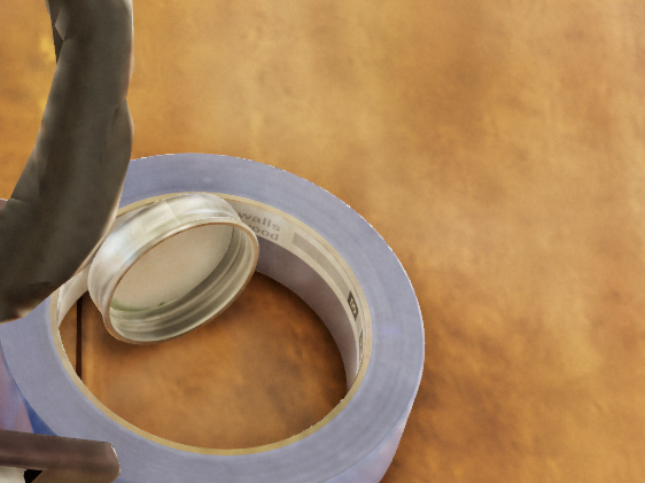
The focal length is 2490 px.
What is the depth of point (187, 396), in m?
0.642
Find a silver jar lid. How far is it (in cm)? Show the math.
Location: (149, 301)
Edges: (96, 305), (251, 228)
Size in the image = √((251 - 96)² + (305 - 228)²) = 173 px
Real size ≈ 4.4 cm
Depth = focal length × real size / size in the image = 2490 × 4.4 / 173 = 63.3 cm
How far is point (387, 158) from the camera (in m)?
0.701
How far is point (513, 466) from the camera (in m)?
0.645
